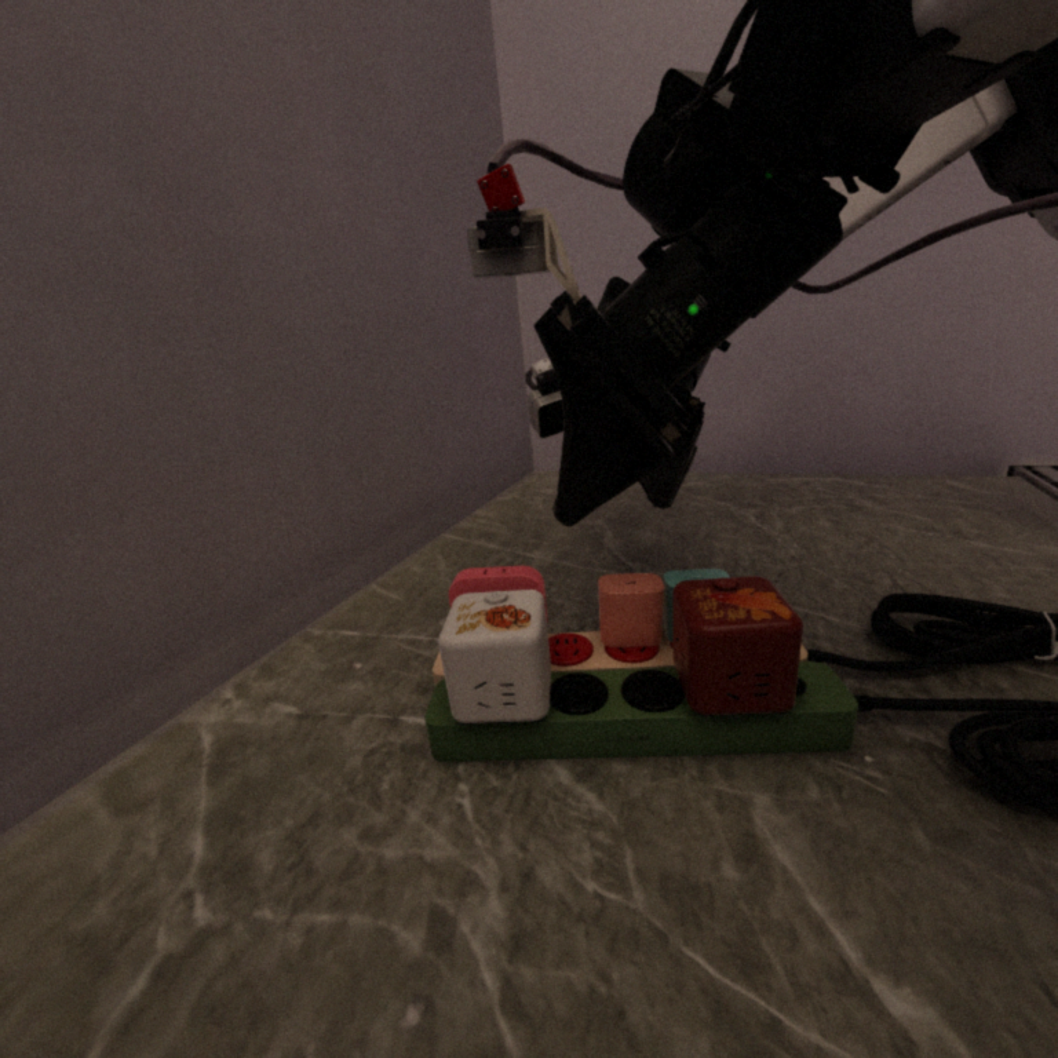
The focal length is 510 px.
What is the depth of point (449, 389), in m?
0.743
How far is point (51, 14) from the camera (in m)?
0.319
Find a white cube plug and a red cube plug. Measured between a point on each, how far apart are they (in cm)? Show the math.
White cube plug: pixel (477, 670), depth ≈ 27.7 cm
Red cube plug: pixel (750, 652), depth ≈ 26.2 cm
Difference across the image ≈ 14.2 cm
Depth difference = 27.7 − 26.2 = 1.5 cm
Distance = √(difference across the image² + depth difference²) = √(14.2² + 1.5²) = 14.3 cm
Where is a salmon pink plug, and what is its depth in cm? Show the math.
Position in the image: (642, 597)
Edge pixels: (630, 573), (630, 647)
Apparent size = 647 − 573 = 74 px
True size ≈ 5.0 cm
Distance = focal length × true size / apparent size = 510 × 5.0 / 74 = 34.5 cm
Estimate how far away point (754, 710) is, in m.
0.275
